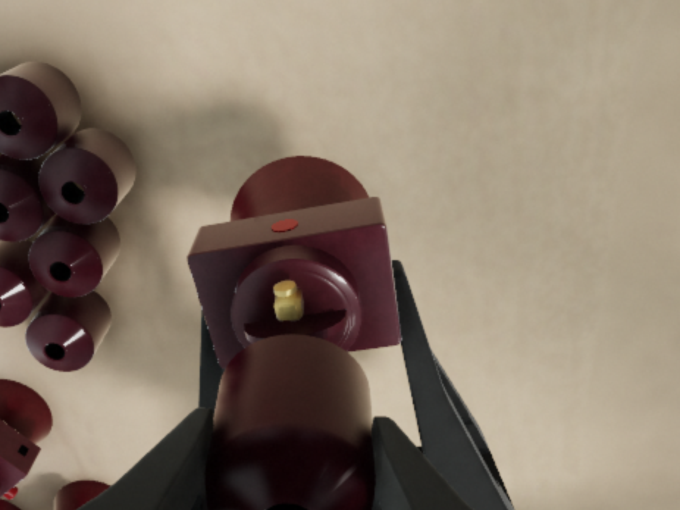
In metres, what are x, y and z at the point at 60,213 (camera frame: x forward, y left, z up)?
(0.234, 0.105, 0.015)

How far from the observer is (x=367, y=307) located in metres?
0.155

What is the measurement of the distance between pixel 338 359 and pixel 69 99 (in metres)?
0.172

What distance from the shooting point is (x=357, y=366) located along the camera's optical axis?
12.1 centimetres

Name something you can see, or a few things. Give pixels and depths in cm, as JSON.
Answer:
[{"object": "dark red cap", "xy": [322, 444], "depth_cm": 9.7}]

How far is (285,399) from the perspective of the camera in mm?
102

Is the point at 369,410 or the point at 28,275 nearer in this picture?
the point at 369,410

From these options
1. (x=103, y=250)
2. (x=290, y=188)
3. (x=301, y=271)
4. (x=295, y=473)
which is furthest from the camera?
(x=103, y=250)

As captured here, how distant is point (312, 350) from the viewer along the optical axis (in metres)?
0.115

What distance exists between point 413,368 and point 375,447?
58 millimetres

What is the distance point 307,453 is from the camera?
0.316 feet

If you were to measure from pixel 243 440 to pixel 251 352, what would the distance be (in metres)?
0.023

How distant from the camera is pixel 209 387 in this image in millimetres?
163

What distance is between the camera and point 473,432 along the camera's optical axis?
0.200 m

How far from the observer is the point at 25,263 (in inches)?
10.00

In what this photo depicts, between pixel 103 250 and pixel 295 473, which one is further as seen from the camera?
pixel 103 250

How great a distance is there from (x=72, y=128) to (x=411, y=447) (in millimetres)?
201

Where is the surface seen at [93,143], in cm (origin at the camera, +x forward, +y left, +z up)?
(23.4, 9.2, 4.1)
